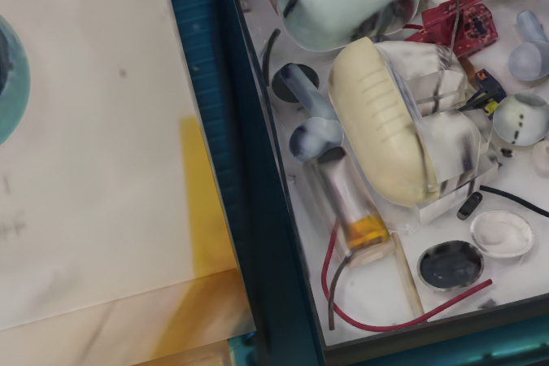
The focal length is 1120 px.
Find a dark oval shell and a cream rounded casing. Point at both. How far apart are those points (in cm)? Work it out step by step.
Dark oval shell: at (462, 262), depth ≈ 30.3 cm
Cream rounded casing: at (388, 130), depth ≈ 30.7 cm
Gap in the image plane ≈ 4.1 cm
Depth gap = 30.7 − 30.3 = 0.4 cm
Straight-line distance = √(gap in the image plane² + depth gap²) = √(4.1² + 0.4²) = 4.1 cm
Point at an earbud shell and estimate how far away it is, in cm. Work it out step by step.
Pixel: (508, 121)
Edge pixels: (522, 91), (522, 145)
Size in the image = 145 − 91 = 54 px
Real size ≈ 1.6 cm
Distance from the camera = focal length × real size ÷ size in the image = 1120 × 1.6 ÷ 54 = 33.2 cm
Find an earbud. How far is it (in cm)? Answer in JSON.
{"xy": [524, 64], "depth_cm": 33.1}
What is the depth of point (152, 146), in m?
0.266
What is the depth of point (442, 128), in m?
0.309
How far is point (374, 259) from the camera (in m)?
0.307
